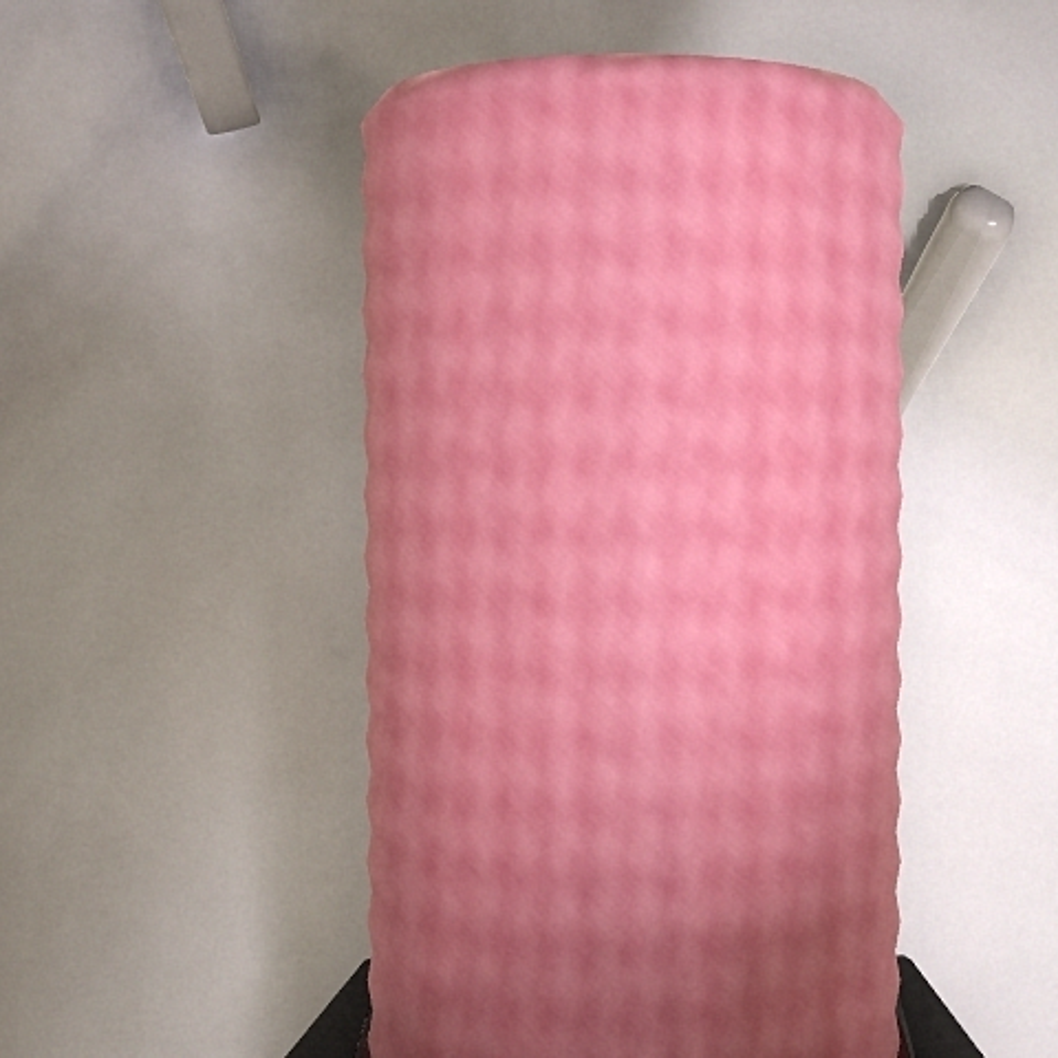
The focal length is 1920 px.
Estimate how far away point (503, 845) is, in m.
0.075
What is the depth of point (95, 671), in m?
0.144
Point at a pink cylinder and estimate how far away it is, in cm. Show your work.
Location: (642, 849)
Edge pixels: (363, 555), (900, 555)
Apparent size = 900 - 363 = 537 px
Actual size ≈ 2.2 cm
Depth = focal length × actual size / apparent size = 1920 × 2.2 / 537 = 7.9 cm
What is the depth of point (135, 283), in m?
0.151
